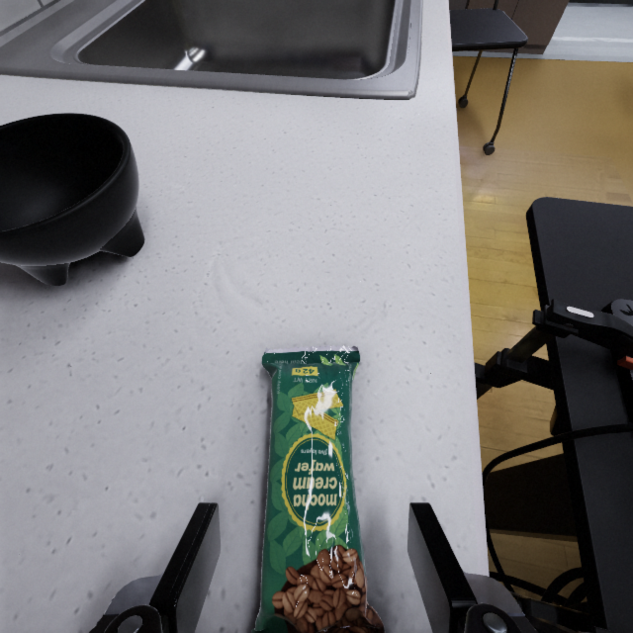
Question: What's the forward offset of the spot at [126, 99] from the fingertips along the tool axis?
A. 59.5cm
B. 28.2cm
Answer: B

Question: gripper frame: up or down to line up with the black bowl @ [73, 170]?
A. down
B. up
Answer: B

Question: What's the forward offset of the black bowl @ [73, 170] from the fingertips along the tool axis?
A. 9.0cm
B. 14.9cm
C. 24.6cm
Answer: B

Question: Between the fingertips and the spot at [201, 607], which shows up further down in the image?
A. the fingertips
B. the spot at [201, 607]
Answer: B

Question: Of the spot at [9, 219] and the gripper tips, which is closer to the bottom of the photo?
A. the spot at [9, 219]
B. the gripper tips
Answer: B

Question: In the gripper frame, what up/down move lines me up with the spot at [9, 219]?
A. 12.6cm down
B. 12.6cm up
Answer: B

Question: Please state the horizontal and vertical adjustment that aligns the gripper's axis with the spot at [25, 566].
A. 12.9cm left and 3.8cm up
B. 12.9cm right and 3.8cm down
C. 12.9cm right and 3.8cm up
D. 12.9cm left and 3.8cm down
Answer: D

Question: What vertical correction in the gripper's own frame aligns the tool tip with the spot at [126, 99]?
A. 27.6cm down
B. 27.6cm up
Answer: B

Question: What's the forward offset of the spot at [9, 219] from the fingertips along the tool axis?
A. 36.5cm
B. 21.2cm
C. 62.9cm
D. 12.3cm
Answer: D

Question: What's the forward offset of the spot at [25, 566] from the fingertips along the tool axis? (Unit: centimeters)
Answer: 1.2cm.

